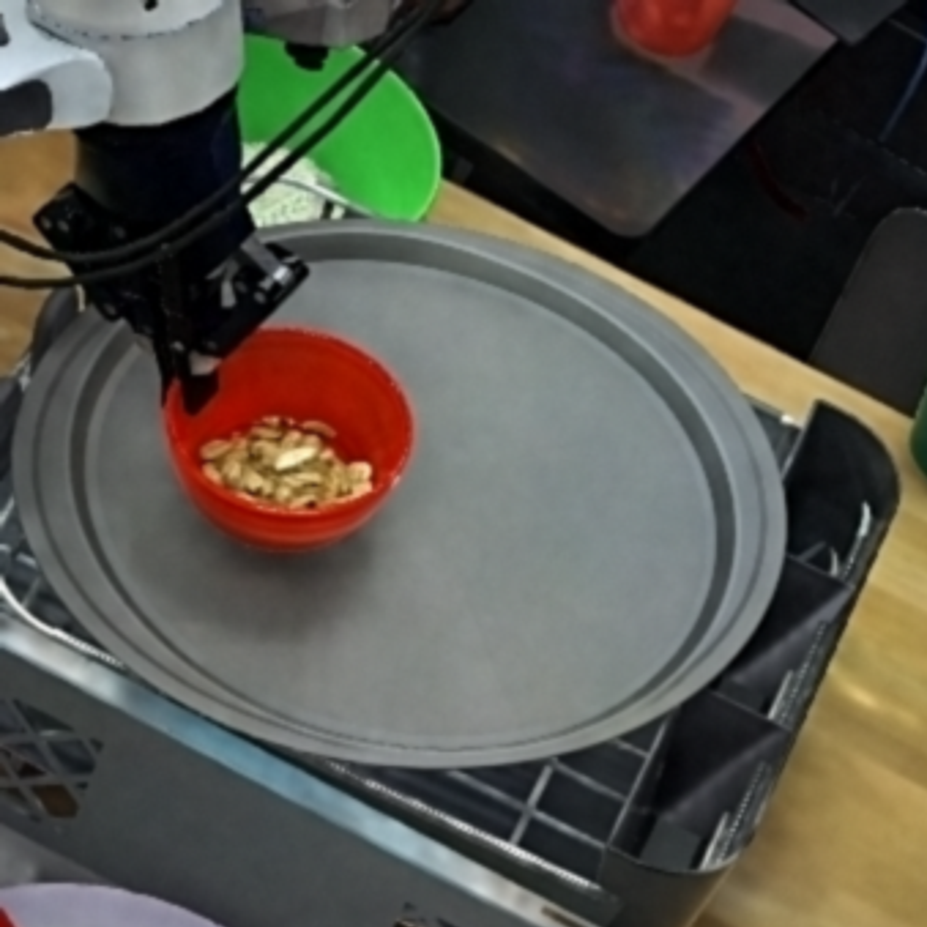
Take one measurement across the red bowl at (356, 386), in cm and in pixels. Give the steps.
Real span ≈ 11.0 cm
Edge pixels: (189, 500), (393, 377)
Apparent span = √((393 − 189)² + (500 − 377)²) = 238 px
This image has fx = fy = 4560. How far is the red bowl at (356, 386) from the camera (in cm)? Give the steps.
Distance = focal length × real span ÷ apparent span = 4560 × 11.0 ÷ 238 = 210.8 cm
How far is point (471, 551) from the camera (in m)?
2.07
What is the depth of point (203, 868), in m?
2.03
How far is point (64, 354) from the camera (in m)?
2.08
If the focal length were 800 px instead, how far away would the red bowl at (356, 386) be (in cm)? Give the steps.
Distance = focal length × real span ÷ apparent span = 800 × 11.0 ÷ 238 = 37.0 cm
